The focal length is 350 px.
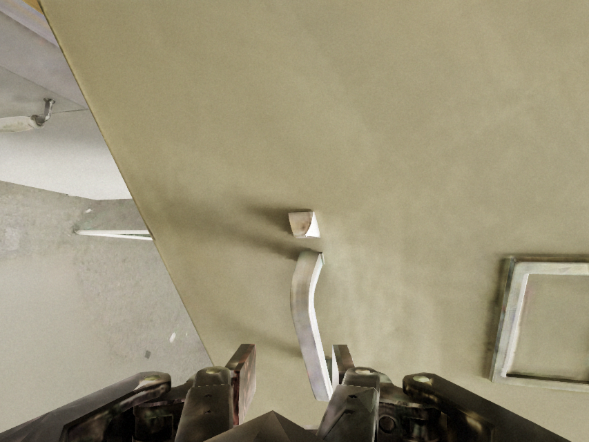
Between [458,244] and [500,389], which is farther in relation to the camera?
[500,389]

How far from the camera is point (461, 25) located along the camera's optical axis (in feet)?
0.354

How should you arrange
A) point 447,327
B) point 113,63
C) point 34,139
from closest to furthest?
point 113,63 < point 447,327 < point 34,139

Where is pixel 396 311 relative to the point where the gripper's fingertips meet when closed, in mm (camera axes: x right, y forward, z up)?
(54, 18, 21)

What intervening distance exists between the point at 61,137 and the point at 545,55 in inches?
28.09

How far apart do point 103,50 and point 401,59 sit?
119 mm

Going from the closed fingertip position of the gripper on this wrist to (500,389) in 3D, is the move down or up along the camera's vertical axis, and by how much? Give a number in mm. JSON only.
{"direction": "down", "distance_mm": 28}

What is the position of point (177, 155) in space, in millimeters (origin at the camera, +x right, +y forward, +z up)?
(-54, 165, 31)

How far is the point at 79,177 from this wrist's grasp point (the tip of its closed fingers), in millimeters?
961

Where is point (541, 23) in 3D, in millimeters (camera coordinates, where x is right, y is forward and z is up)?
(75, 102, 60)

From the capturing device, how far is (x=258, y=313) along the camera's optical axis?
0.213 meters

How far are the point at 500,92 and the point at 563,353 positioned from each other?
139 mm

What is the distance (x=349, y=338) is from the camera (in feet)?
0.670

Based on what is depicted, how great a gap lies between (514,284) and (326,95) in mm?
117

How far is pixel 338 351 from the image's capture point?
151 millimetres

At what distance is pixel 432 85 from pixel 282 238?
9.6cm

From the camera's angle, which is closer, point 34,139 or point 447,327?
point 447,327

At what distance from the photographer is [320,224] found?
0.539ft

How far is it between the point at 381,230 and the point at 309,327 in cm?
5.6

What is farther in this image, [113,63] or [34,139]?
[34,139]

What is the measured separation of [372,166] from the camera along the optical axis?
0.142 metres

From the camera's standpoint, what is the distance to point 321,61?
12.5 centimetres

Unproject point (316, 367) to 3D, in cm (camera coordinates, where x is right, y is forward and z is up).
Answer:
(1.2, 17.5, -7.4)

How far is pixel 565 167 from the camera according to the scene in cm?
12.2

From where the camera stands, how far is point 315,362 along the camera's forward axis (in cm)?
17.3

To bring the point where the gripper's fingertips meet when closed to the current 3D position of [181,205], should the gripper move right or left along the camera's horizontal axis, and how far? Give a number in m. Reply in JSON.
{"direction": "left", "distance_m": 0.058}

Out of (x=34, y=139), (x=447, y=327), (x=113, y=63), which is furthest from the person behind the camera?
(x=34, y=139)
